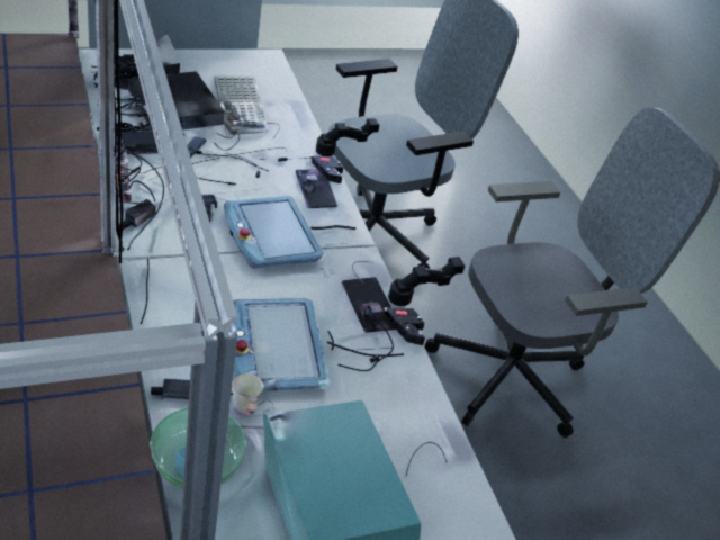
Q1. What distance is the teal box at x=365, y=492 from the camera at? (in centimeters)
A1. About 175 cm

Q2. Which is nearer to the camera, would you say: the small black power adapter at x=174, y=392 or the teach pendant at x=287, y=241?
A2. The small black power adapter

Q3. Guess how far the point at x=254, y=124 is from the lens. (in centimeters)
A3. About 297 cm

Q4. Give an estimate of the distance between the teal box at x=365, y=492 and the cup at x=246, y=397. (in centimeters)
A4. About 45 cm

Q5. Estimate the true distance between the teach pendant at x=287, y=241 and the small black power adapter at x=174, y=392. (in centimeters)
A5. About 65 cm

